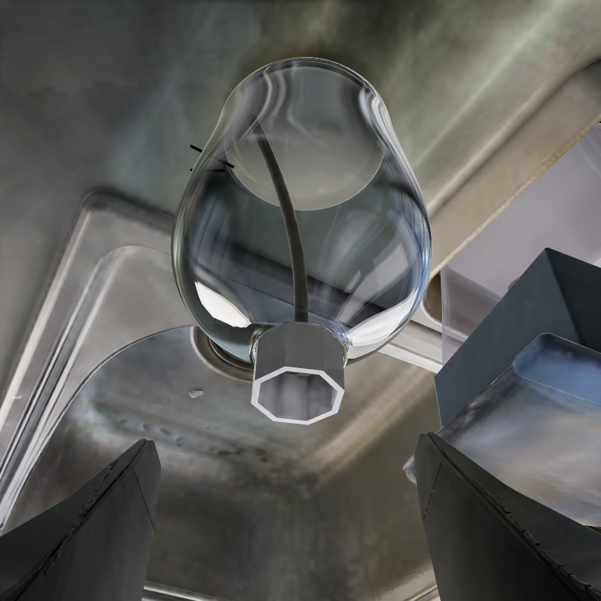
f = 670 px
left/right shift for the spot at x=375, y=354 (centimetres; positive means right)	7
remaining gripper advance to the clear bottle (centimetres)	3
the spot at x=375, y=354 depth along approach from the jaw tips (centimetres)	30
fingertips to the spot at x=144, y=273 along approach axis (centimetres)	13
